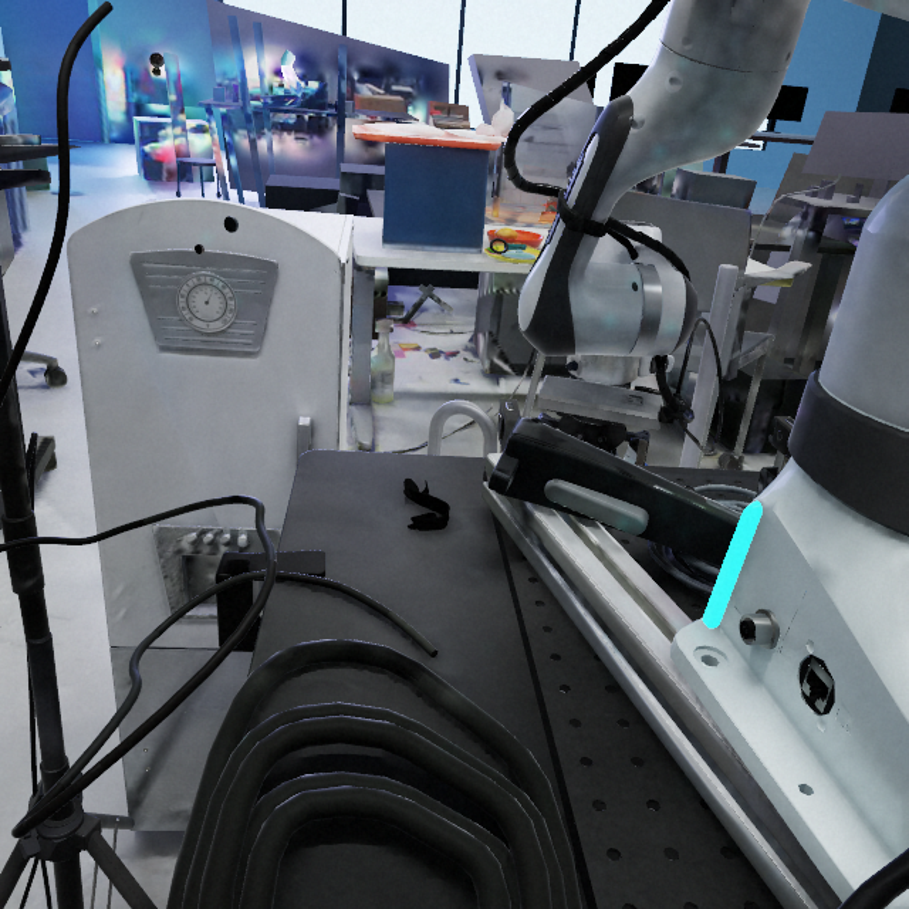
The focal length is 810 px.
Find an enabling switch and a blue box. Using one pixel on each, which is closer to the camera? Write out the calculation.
Enabling switch: at (688, 517), depth ≈ 49.7 cm
Blue box: at (436, 213), depth ≈ 214.8 cm
Depths: 49.7 < 214.8
Closer: enabling switch
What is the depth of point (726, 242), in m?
1.844
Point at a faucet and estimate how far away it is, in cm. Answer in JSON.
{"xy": [442, 412], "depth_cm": 108.7}
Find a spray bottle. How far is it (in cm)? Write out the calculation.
Position in the image: (384, 385)
Edge pixels: (382, 318), (382, 403)
Span in pixels = 403 - 318 = 85 px
Actual span ≈ 28.3 cm
Depth = focal length · actual span / span in pixels = 810 · 28.3 / 85 = 269.7 cm
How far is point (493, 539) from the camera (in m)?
0.591
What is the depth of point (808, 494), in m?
0.347
